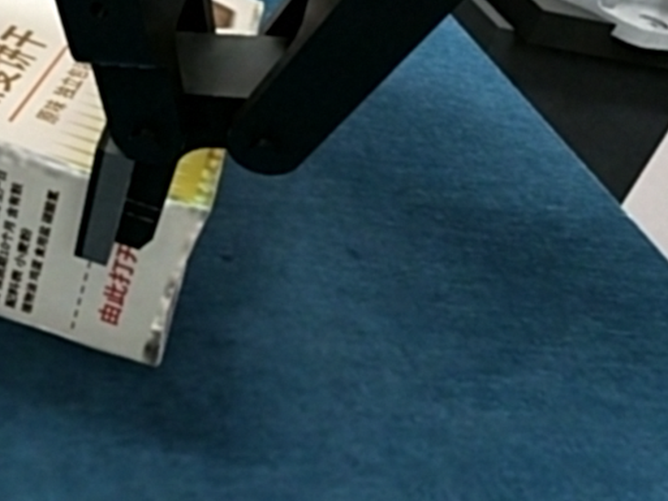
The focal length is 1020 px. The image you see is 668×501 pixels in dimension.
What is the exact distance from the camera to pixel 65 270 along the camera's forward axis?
0.233 meters

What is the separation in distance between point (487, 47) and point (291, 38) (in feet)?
1.422

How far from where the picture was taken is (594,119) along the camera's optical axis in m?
0.634

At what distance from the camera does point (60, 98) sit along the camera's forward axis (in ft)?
0.808

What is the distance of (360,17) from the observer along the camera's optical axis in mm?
134

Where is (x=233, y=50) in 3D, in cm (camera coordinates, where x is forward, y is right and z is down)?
(16.2, -1.6, -3.2)

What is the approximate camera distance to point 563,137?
2.085 feet

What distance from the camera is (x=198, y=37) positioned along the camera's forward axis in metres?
0.164

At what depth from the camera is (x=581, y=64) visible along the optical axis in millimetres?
606

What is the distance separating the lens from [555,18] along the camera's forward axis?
563 millimetres

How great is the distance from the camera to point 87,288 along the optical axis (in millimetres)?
235

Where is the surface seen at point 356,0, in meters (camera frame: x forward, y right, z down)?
(0.132, 0.002, -0.032)

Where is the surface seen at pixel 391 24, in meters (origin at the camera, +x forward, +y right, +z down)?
(0.134, 0.007, -0.029)
